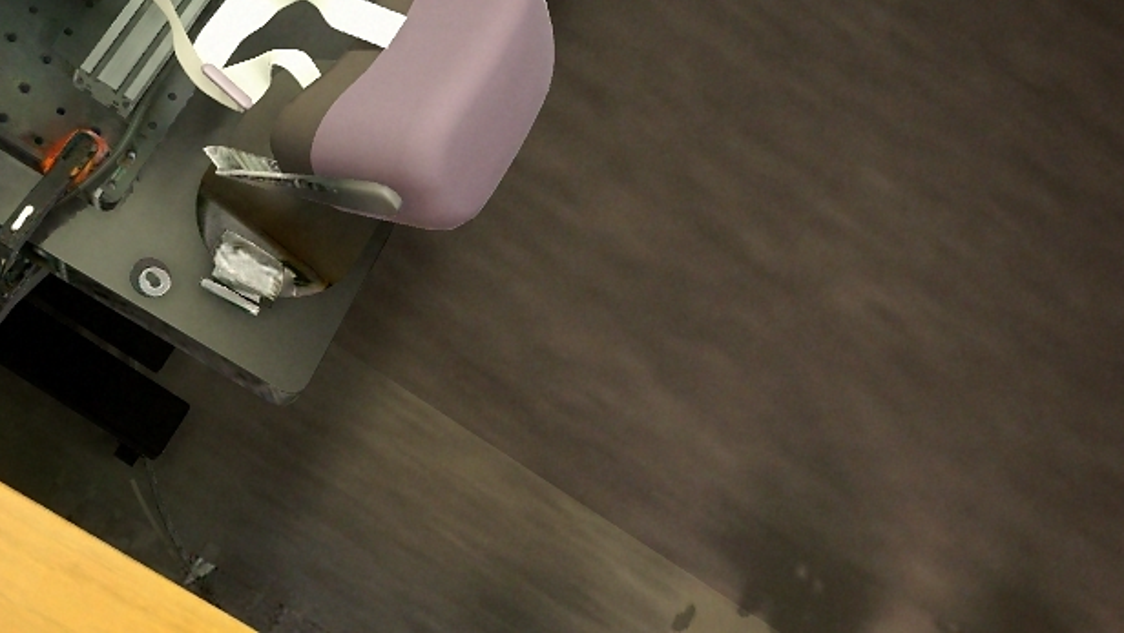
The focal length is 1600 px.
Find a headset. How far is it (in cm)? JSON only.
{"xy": [438, 141], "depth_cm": 84.2}
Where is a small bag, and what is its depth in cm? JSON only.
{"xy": [234, 265], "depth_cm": 98.6}
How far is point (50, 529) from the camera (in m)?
0.87
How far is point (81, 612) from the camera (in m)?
0.86
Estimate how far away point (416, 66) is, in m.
0.87
